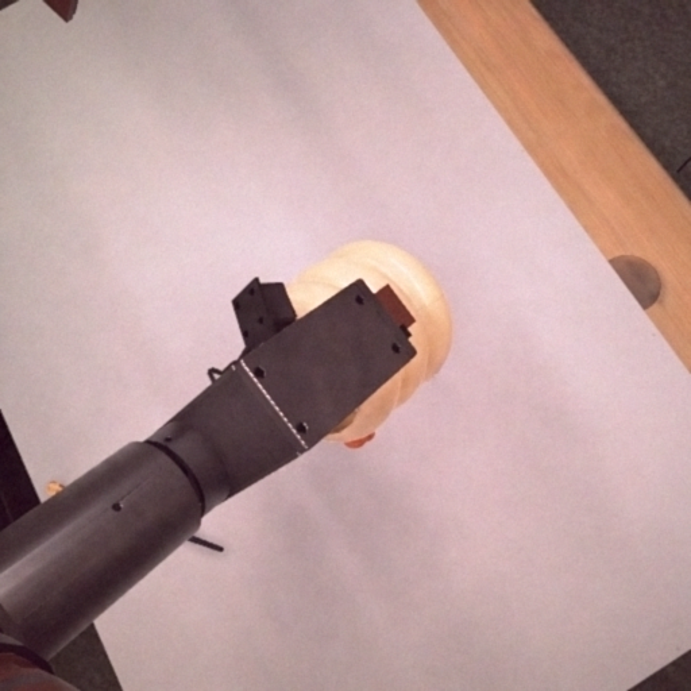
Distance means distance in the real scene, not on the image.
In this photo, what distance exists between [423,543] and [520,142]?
365 millimetres

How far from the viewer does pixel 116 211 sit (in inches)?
28.18

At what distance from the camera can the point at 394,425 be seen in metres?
0.642

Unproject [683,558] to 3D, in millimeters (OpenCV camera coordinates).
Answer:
(251, 158, 597)

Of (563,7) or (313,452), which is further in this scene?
(563,7)

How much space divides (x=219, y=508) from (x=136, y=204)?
0.280 meters

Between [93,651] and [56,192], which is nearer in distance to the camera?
[56,192]

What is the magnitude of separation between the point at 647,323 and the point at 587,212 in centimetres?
11.5

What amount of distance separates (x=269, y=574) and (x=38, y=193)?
39.7 centimetres

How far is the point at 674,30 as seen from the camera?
1448 millimetres

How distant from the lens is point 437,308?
48.7cm

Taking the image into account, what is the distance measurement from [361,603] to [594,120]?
46.6cm

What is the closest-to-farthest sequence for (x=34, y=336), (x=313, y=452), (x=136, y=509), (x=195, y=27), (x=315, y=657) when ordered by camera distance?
1. (x=136, y=509)
2. (x=315, y=657)
3. (x=313, y=452)
4. (x=34, y=336)
5. (x=195, y=27)

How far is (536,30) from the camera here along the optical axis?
2.481ft

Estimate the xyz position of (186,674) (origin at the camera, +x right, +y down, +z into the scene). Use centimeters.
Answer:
(-11.9, 24.6, 60.2)

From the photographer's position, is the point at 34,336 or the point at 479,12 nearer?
the point at 34,336

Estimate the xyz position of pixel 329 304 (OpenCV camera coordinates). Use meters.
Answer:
(-0.007, -0.018, 0.344)

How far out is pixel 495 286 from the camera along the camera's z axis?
668 mm

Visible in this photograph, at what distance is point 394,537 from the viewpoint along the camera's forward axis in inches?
24.33

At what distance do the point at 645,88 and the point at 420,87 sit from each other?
861mm

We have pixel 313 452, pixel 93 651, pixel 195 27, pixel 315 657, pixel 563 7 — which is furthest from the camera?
pixel 563 7

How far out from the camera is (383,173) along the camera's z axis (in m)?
0.705

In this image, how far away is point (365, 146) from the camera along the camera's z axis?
0.714m
